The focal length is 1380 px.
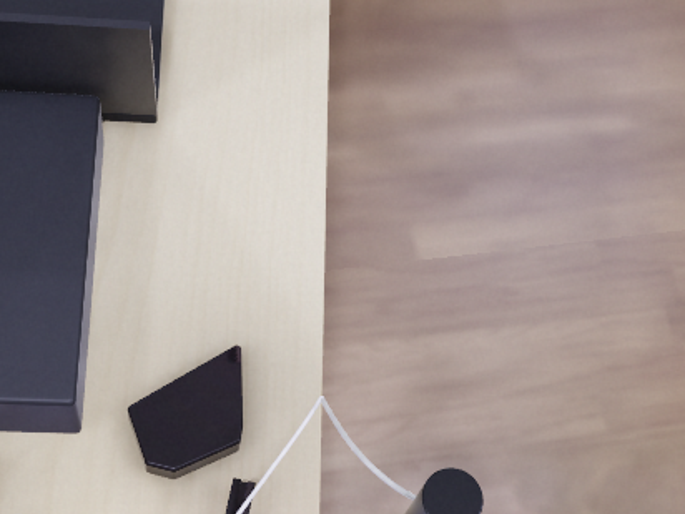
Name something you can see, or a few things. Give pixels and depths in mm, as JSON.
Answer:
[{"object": "power brick", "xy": [198, 413], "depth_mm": 1219}]

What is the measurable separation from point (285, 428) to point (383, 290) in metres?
0.901

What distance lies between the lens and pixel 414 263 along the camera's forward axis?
2.167 metres

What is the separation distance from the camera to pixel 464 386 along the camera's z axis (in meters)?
2.087

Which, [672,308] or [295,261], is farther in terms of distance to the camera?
[672,308]

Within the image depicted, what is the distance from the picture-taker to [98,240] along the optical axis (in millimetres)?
1311

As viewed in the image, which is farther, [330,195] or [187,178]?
[330,195]

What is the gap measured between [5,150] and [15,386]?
22.4 cm

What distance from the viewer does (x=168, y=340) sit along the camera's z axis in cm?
127.7

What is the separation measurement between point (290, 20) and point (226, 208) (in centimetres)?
22.8

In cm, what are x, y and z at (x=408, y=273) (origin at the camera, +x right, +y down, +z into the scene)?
(10.3, 2.6, 215.8)

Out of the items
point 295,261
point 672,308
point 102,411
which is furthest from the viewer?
point 672,308

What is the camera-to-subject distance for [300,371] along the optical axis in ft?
4.194

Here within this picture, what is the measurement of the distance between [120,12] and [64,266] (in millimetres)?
320

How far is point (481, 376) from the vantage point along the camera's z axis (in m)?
2.097

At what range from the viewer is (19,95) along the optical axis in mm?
1266

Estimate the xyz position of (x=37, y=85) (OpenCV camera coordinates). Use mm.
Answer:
(-280, -157, 1270)

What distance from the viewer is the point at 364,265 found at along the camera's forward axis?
2.156 m
